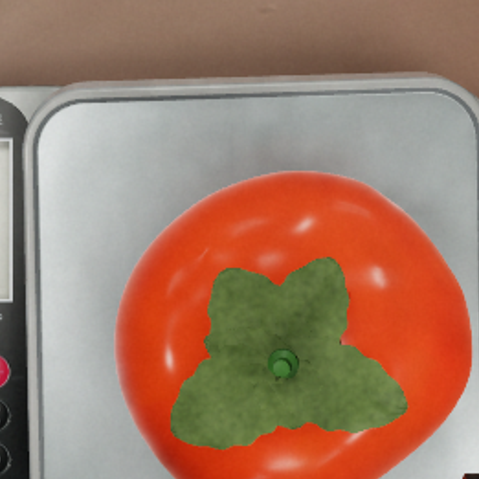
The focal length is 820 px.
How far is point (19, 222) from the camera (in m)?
0.271
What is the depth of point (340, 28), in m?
0.292
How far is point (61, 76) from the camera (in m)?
0.294
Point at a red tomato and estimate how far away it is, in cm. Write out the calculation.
Pixel: (250, 345)
Edges: (147, 445), (427, 235)
Apparent size = sqrt((427 - 147)^2 + (445 - 235)^2) = 350 px
Physical size ≈ 8.4 cm
Distance from the camera = focal length * physical size / apparent size = 820 * 8.4 / 350 = 19.7 cm
